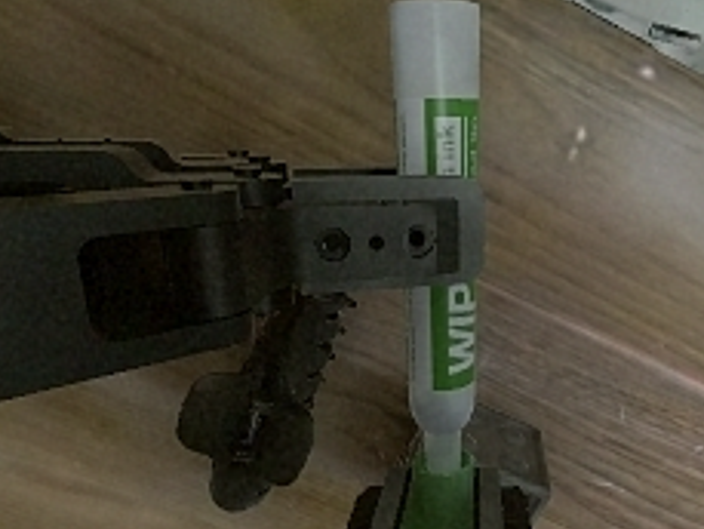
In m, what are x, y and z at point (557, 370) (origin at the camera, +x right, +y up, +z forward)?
(0.094, -0.047, 0.271)

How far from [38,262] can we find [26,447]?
27.4 centimetres

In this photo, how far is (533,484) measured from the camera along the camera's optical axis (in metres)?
0.229

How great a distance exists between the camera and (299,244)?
12.4 cm

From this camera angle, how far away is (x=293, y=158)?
10.81 inches

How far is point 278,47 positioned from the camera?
266mm

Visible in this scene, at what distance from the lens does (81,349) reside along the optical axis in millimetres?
98

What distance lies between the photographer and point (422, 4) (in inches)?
5.08

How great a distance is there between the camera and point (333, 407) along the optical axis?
0.296m

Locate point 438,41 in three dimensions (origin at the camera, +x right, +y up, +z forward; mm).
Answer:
(19, 42, 130)

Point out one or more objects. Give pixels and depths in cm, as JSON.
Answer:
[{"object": "green cylinder", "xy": [450, 499], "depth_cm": 15.3}]

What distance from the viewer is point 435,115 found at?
0.133 meters
